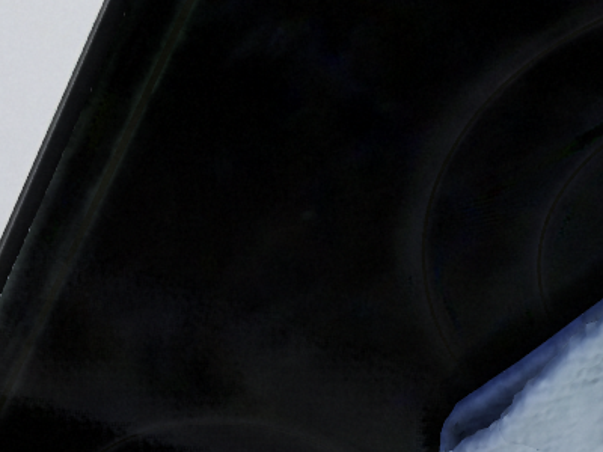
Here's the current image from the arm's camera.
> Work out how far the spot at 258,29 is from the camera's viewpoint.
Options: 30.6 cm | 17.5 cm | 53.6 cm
53.6 cm
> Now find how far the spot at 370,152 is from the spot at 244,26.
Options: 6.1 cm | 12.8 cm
6.1 cm
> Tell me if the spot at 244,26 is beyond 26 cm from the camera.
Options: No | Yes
Yes
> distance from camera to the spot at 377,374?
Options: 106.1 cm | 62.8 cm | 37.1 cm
62.8 cm
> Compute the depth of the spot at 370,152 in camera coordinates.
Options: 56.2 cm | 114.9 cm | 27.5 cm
56.2 cm
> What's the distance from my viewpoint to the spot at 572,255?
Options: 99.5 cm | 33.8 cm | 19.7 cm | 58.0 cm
58.0 cm
